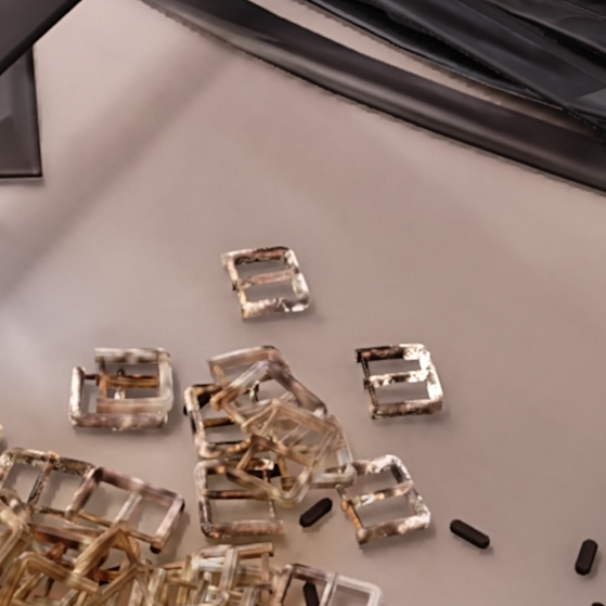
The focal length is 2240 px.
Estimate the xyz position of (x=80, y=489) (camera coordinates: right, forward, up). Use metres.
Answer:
(-0.051, 0.514, -0.043)

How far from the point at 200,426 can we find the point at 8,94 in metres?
0.148

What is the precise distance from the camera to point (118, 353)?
55.5cm

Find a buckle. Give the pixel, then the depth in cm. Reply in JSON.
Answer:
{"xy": [433, 407], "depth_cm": 54.6}

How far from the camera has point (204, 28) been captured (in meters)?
0.671

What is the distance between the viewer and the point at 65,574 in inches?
19.05

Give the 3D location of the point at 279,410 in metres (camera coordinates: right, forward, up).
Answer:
(-0.006, 0.532, -0.026)

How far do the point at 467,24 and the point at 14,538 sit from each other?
250 millimetres

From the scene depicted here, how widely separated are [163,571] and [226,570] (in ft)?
0.046

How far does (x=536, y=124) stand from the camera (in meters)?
0.641

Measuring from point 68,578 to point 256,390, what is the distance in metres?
0.086

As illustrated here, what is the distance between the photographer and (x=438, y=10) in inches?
26.36

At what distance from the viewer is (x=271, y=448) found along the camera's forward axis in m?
0.526

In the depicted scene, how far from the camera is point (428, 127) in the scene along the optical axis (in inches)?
25.13

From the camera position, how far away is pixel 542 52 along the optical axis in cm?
65.6
